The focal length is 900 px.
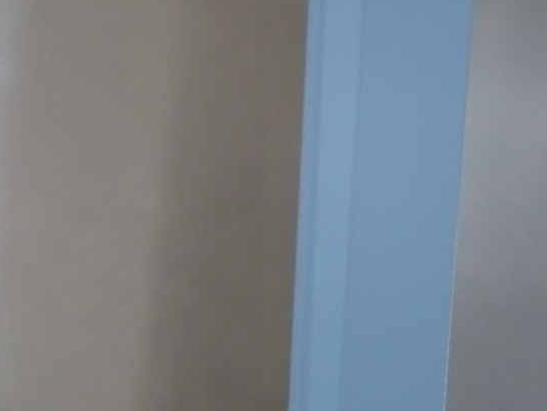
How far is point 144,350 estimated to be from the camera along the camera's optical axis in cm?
9.6

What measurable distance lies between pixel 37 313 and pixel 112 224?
12 millimetres

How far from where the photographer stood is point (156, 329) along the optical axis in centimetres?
9.6

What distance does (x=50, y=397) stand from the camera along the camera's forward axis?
9.8 cm

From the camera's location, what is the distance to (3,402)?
0.098 m

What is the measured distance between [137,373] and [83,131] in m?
0.026

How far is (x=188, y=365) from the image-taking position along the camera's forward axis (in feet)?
0.317

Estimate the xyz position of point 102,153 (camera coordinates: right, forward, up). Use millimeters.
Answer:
(-17, 93, 5)

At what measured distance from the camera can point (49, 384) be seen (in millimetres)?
98

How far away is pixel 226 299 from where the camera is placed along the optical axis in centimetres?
9.5

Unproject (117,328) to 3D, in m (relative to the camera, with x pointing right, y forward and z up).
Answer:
(-0.016, 0.096, -0.013)

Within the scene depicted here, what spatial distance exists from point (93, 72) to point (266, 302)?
30mm

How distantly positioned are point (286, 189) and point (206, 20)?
0.062 ft

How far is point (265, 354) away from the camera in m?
0.096

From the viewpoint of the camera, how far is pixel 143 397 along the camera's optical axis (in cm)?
9.7

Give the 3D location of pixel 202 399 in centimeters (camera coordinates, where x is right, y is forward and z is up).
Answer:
(-0.8, 9.7, -2.1)
